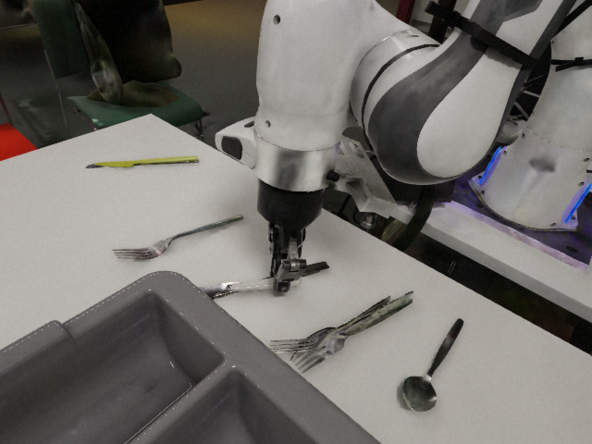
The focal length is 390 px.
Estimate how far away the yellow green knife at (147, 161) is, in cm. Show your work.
Real size ≈ 17.1 cm
Endpoints: (101, 165), (197, 158)
Size in pixels = √((197 − 101)² + (165 − 158)²) = 96 px
Distance from the camera = focal length × real size / size in pixels = 390 × 17.1 / 96 = 69.5 cm
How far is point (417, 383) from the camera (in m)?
0.46
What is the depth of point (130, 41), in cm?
152.5
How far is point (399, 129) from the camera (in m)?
0.28
